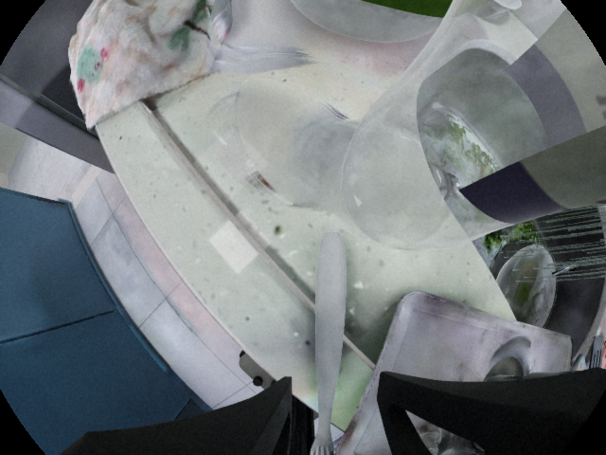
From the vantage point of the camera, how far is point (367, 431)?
99mm

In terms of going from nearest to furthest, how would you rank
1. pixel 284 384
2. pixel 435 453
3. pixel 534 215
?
1. pixel 534 215
2. pixel 284 384
3. pixel 435 453

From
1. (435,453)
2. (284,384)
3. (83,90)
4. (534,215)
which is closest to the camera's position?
(534,215)

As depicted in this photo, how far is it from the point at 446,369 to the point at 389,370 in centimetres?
4.6

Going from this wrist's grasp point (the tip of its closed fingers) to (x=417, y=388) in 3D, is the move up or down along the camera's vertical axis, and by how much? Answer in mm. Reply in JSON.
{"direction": "up", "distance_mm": 19}

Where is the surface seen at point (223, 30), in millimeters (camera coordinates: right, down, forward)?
(-68, -169, 146)

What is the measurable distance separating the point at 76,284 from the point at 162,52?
136.9 centimetres

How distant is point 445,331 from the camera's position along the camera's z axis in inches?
5.00

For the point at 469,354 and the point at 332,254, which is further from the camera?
the point at 469,354

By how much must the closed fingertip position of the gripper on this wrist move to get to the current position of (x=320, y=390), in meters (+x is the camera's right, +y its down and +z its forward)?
(-0.003, 0.025, 0.031)

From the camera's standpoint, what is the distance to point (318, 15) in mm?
127

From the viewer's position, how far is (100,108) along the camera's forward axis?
120mm

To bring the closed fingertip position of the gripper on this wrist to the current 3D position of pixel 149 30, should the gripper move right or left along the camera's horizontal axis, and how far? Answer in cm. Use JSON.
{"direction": "left", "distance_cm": 12.4}

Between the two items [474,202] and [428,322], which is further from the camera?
[428,322]

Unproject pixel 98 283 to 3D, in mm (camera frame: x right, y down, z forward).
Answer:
(-1192, 328, 983)

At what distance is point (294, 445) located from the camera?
1.395 feet

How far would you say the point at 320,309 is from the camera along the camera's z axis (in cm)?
10.2

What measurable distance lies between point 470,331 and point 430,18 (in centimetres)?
21.6

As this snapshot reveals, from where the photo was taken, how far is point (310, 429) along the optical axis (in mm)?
544

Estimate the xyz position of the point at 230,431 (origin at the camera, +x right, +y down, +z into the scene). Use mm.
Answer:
(-11, 30, 25)

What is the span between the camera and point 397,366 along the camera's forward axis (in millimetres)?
117

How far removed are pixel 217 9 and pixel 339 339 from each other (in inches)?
9.51

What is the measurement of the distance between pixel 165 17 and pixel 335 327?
0.235 metres

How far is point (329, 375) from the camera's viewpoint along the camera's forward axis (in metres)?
0.104

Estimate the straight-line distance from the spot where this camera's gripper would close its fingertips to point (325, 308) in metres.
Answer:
0.036

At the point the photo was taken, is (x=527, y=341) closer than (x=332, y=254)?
No

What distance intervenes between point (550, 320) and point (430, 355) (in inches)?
16.03
